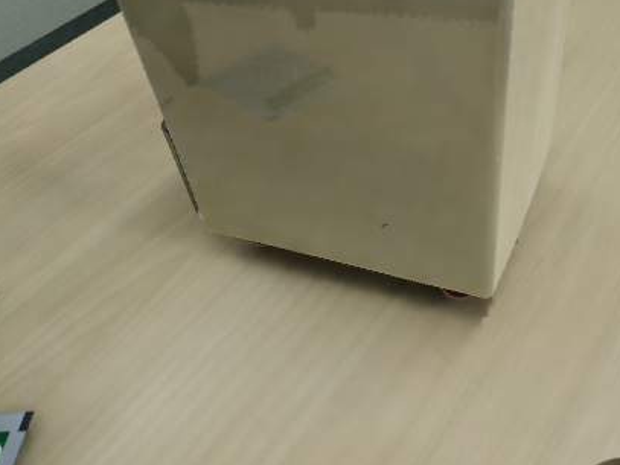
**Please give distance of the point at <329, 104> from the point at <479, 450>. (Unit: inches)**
6.1 inches

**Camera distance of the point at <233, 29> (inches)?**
10.2 inches

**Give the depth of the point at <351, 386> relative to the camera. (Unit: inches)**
12.0 inches

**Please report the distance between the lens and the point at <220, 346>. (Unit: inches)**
13.2 inches

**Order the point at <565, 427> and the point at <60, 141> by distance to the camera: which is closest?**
the point at <565, 427>

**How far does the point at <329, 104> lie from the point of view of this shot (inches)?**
10.4 inches

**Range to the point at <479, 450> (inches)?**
10.7 inches

